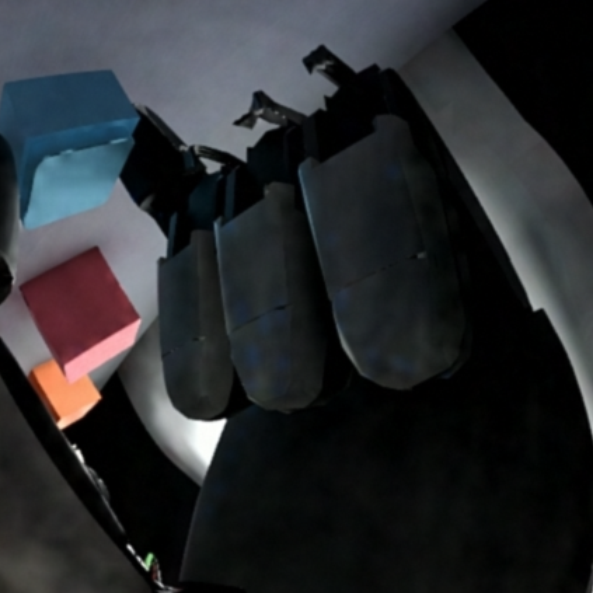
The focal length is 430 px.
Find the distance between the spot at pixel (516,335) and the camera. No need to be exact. 7 cm
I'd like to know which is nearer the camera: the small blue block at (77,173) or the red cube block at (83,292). the small blue block
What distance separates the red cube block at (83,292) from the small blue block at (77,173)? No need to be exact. 18 cm
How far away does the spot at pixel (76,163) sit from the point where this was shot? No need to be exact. 8 cm
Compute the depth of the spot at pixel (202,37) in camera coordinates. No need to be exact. 15 cm
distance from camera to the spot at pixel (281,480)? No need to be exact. 8 cm
